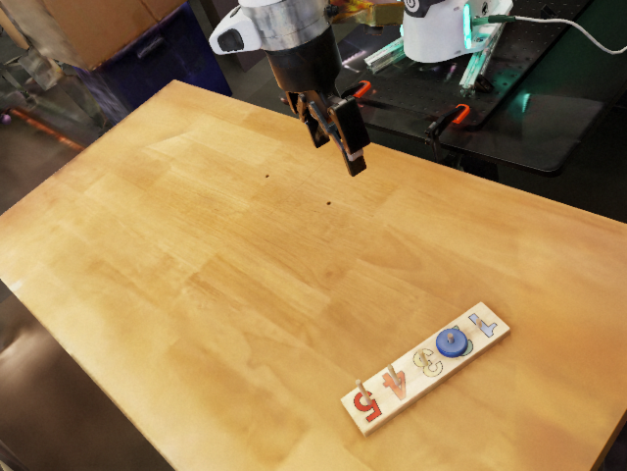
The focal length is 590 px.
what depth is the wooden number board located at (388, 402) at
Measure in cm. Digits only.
69.0

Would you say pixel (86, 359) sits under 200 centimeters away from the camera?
yep

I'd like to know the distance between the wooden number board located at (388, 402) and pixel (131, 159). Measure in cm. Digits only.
83.0

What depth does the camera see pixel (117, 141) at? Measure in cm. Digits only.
133.5

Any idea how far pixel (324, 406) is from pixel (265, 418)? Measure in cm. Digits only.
7.8

